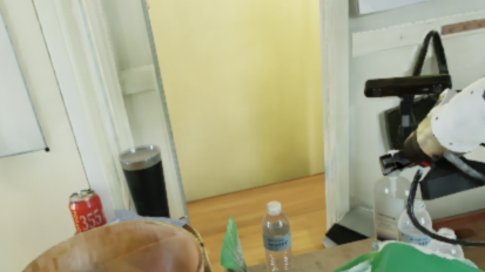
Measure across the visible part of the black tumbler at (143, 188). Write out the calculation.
Real span: about 7.7 cm
Edge pixels: (130, 192), (165, 184)
Apparent span = sqrt((165 - 130)^2 + (192 - 184)^2) = 36 px
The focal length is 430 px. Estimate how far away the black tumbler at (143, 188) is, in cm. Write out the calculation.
Depth = focal length * real span / apparent span = 430 * 7.7 / 36 = 92.0 cm
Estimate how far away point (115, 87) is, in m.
1.916
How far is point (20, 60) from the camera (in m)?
1.820
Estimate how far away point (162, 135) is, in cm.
207.1
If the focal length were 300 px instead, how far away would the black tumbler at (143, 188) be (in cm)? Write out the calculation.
Depth = focal length * real span / apparent span = 300 * 7.7 / 36 = 64.2 cm
